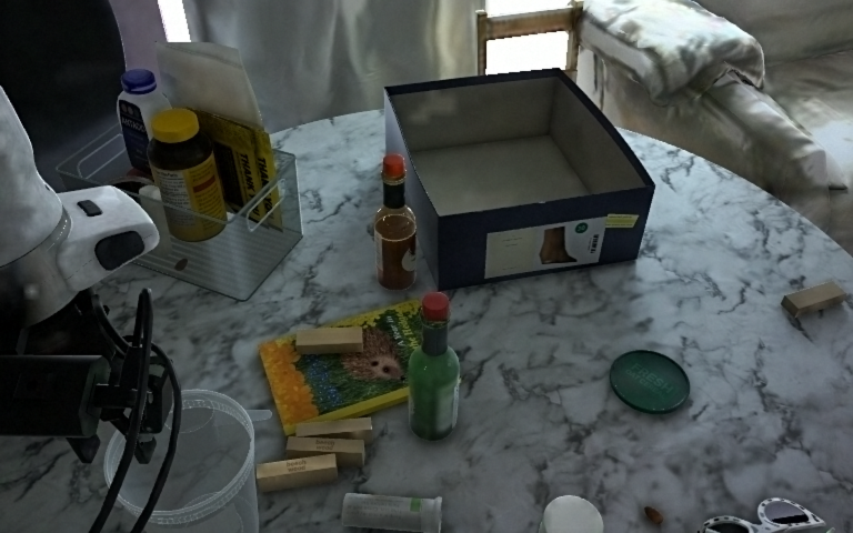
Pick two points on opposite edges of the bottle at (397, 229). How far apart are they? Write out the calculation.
Actual span ≈ 4.8 cm
Endpoints: (374, 229), (416, 229)
Span in pixels = 416 - 374 = 42 px
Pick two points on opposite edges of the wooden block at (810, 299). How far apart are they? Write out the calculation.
Actual span ≈ 7.6 cm
Endpoints: (784, 308), (842, 289)
Span in pixels = √((842 - 784)² + (308 - 289)²) = 61 px
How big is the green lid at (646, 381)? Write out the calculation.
Actual span ≈ 8.7 cm
Endpoints: (610, 381), (689, 381)
Span in pixels = 689 - 610 = 79 px
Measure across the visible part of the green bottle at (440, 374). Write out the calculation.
Actual span ≈ 4.8 cm
Endpoints: (408, 374), (459, 374)
Span in pixels = 459 - 408 = 51 px
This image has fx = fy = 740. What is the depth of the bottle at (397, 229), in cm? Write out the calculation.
Distance from the camera = focal length × actual span / span in pixels = 740 × 4.8 / 42 = 84.6 cm
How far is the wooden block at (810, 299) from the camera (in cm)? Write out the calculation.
Distance from the camera = focal length × actual span / span in pixels = 740 × 7.6 / 61 = 92.2 cm
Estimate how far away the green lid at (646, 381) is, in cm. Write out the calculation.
Distance from the camera = focal length × actual span / span in pixels = 740 × 8.7 / 79 = 81.5 cm
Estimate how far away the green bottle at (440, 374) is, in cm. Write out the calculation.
Distance from the camera = focal length × actual span / span in pixels = 740 × 4.8 / 51 = 69.6 cm
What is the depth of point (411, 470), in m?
0.72
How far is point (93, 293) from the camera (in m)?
0.49
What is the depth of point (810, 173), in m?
1.55
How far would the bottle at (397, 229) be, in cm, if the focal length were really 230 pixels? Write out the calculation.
Distance from the camera = focal length × actual span / span in pixels = 230 × 4.8 / 42 = 26.3 cm
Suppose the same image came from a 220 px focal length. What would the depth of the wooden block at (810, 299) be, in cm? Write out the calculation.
Distance from the camera = focal length × actual span / span in pixels = 220 × 7.6 / 61 = 27.4 cm
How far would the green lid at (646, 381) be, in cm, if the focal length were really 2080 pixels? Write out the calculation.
Distance from the camera = focal length × actual span / span in pixels = 2080 × 8.7 / 79 = 229.1 cm
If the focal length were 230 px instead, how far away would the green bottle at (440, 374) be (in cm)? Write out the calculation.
Distance from the camera = focal length × actual span / span in pixels = 230 × 4.8 / 51 = 21.6 cm
